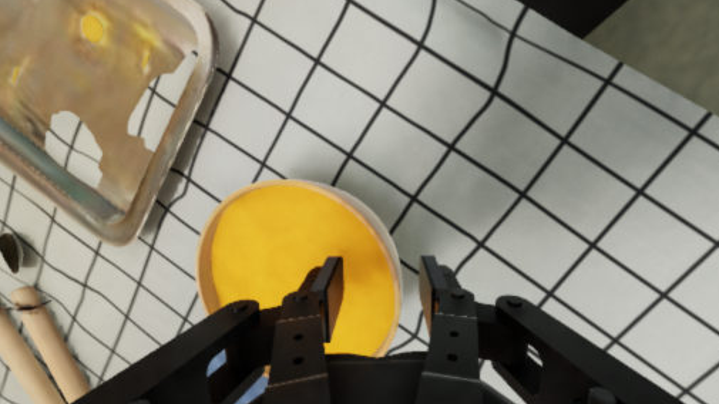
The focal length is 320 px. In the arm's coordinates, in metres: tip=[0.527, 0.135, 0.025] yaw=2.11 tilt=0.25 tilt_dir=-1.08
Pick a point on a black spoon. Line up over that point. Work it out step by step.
Black spoon: at (14, 259)
Going straight down, the gripper lands at: (384, 274)
Error right in the image ≈ -0.349 m
Error up in the image ≈ -0.038 m (measured in the arm's xy plane; from this camera angle, the point appears above the landing spot)
Image right, in the arm's axes = (cos(yaw), sin(yaw)) = (cos(2.11), sin(2.11)) = (-0.513, 0.858)
Image up, in the arm's axes = (-sin(yaw), cos(yaw)) = (-0.858, -0.513)
Move = error right × image right + error up × image up = -0.349 × (-0.513, 0.858) + (-0.038) × (-0.858, -0.513) = (0.212, -0.280) m
Goal = tip + move = (0.527, 0.135) + (0.212, -0.280) = (0.739, -0.145) m
Distance to move = √(0.212² + (-0.280)²) = 0.351 m
Lined up before moving (within 0.02 m)? 0.351 ≥ 0.02, so no
